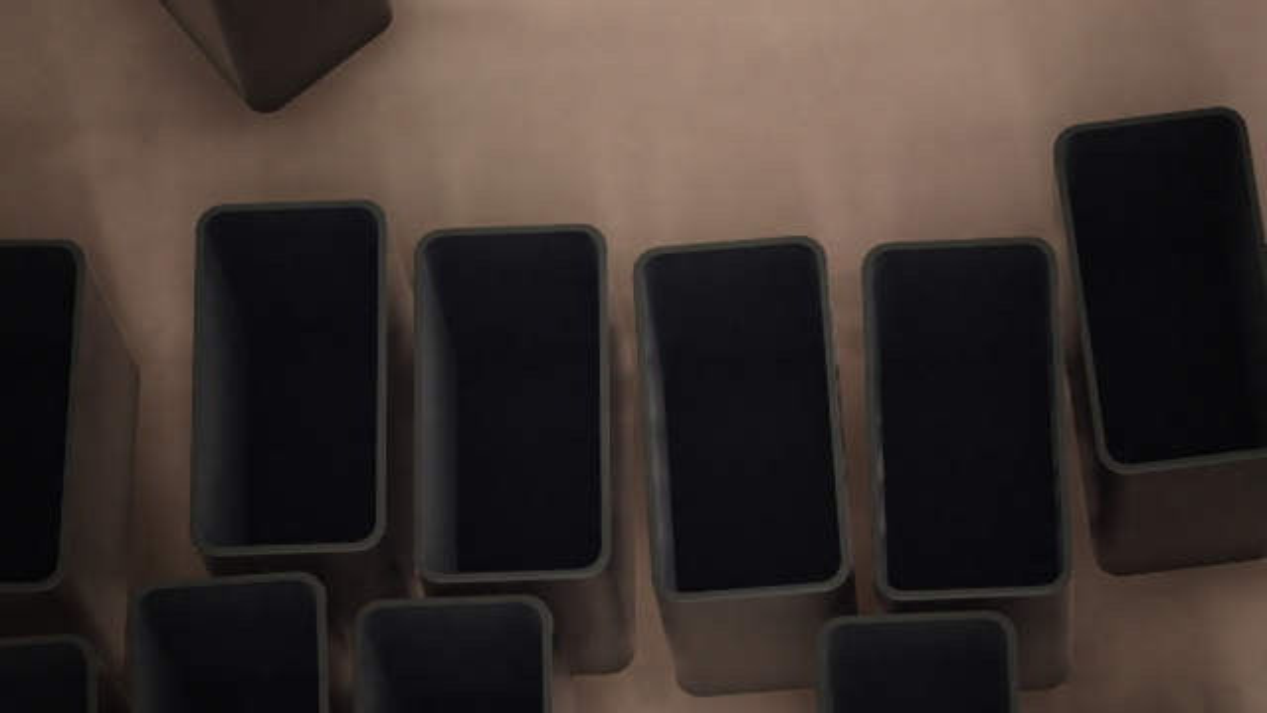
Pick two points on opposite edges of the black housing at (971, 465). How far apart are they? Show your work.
True size ≈ 2.8 cm
Edges: (869, 469), (1066, 462)
Apparent size = √((1066 - 869)² + (469 - 462)²) = 197 px
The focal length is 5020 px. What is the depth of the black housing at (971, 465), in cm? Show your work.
Distance = focal length × true size / apparent size = 5020 × 2.8 / 197 = 71.4 cm
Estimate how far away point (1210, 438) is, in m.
0.770
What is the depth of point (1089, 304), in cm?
77.9
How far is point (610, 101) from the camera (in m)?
0.800
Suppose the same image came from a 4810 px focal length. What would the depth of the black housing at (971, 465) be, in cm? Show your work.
Distance = focal length × true size / apparent size = 4810 × 2.8 / 197 = 68.4 cm
